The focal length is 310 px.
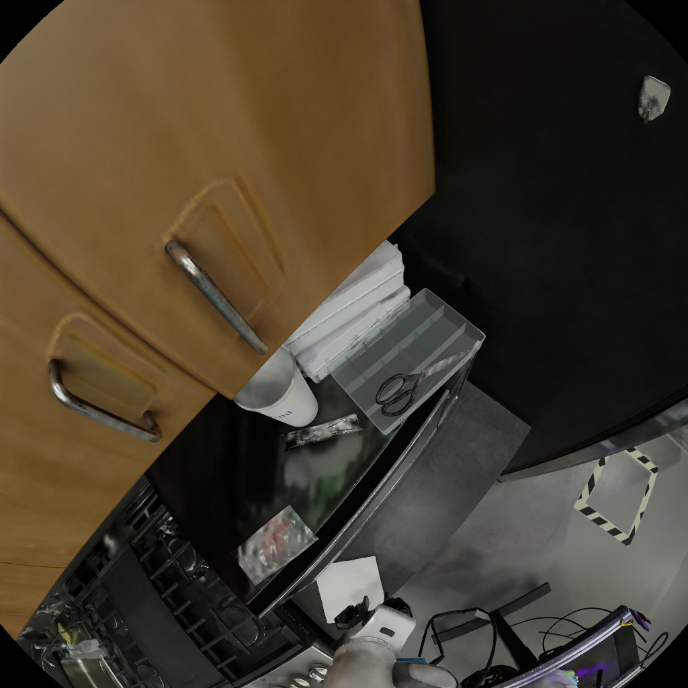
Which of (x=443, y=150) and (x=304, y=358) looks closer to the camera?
(x=443, y=150)

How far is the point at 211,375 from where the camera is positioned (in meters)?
0.228

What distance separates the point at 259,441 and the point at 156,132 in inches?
16.40

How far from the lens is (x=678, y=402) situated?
230 mm

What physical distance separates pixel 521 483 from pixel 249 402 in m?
1.476

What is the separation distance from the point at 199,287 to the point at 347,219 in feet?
0.514

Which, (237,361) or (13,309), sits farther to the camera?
(237,361)

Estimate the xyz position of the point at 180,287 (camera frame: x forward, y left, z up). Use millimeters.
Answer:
(168, 101, 35)

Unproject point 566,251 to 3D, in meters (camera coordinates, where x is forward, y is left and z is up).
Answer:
(0.277, -0.258, 0.107)

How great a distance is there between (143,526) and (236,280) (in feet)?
2.670

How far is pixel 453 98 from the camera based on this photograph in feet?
0.778

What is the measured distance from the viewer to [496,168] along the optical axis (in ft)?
0.899

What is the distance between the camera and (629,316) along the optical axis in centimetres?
25.0

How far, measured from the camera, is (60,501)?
0.547 feet

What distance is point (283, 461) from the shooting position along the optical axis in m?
0.414

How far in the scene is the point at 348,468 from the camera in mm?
391

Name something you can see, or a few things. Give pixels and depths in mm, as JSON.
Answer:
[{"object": "scissors", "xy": [442, 365], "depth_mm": 415}, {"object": "griddle", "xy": [162, 631], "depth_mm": 440}, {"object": "stove grate", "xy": [293, 639], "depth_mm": 429}, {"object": "flat rectangular packet", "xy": [271, 557], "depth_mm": 340}]

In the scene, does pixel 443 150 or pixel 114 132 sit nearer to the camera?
pixel 114 132
